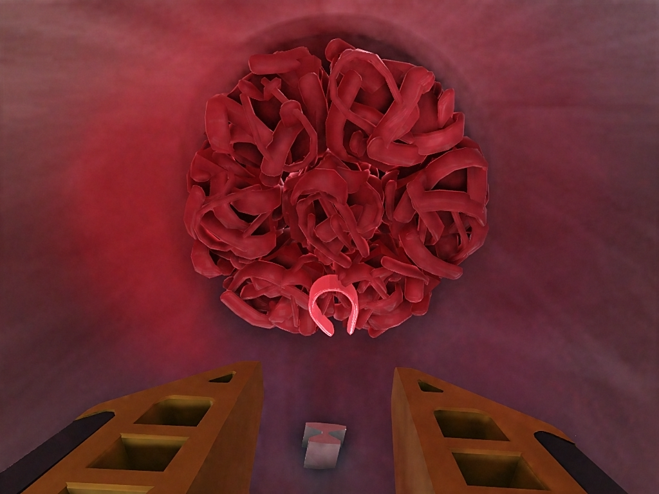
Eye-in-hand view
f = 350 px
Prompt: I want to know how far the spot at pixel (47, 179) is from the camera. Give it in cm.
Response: The spot at pixel (47, 179) sits 9.7 cm from the camera.

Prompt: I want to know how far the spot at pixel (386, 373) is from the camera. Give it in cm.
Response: The spot at pixel (386, 373) sits 17.1 cm from the camera.

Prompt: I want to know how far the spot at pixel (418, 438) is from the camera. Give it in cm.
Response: The spot at pixel (418, 438) sits 5.8 cm from the camera.

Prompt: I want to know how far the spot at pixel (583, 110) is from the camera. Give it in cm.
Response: The spot at pixel (583, 110) sits 9.5 cm from the camera.

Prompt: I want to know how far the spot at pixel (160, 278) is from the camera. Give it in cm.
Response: The spot at pixel (160, 278) sits 15.4 cm from the camera.

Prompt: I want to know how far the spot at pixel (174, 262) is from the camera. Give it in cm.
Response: The spot at pixel (174, 262) sits 16.8 cm from the camera.

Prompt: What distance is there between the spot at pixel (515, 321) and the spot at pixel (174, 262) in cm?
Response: The spot at pixel (515, 321) and the spot at pixel (174, 262) sit about 15.2 cm from each other.

